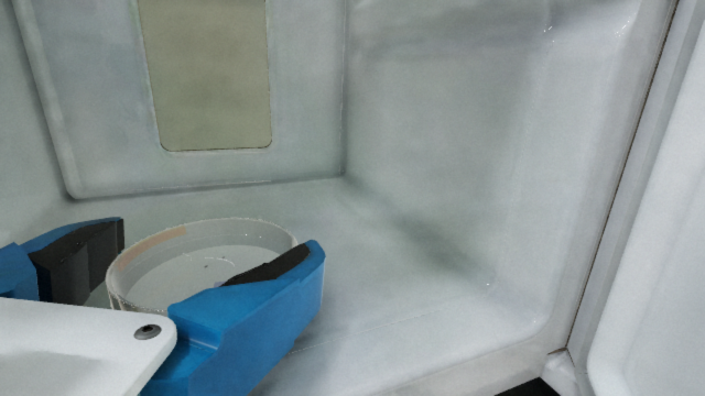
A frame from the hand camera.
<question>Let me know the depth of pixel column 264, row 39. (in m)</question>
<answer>0.310 meters</answer>
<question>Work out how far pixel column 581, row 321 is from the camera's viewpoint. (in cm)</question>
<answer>16.6 centimeters</answer>
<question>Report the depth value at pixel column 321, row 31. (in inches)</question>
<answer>12.9 inches</answer>
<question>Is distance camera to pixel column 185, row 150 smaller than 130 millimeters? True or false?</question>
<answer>false</answer>
